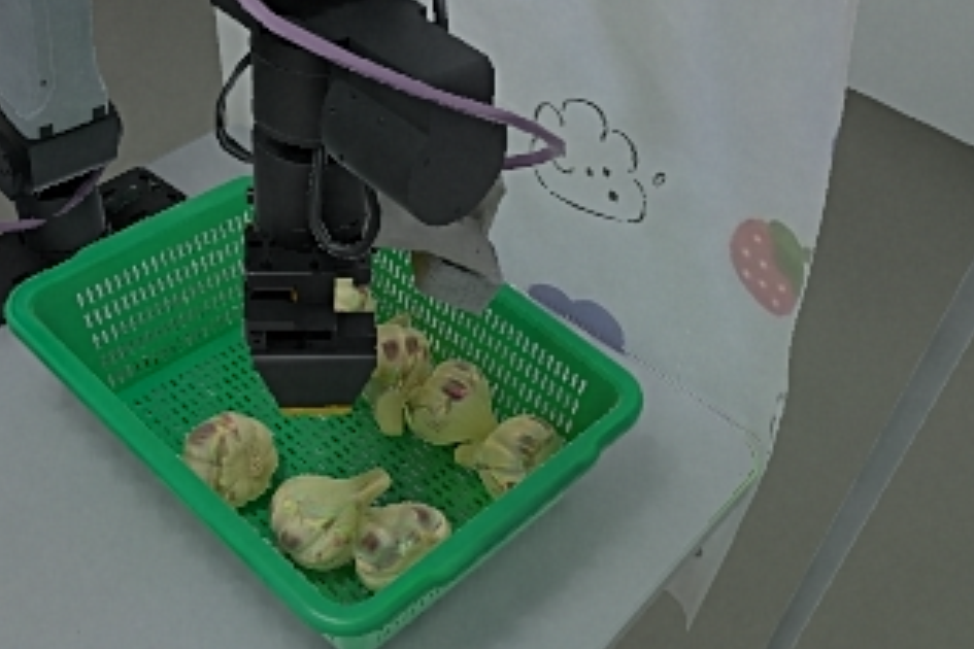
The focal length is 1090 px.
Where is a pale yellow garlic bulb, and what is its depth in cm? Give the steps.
Location: (298, 520)
Edge pixels: (327, 476), (335, 567)
Apparent size = √((335 − 327)² + (567 − 476)²) = 91 px
Real size ≈ 5.8 cm
Depth = focal length × real size ÷ apparent size = 1090 × 5.8 ÷ 91 = 69.5 cm
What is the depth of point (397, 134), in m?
0.44
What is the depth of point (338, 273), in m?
0.53
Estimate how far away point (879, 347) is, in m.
2.03
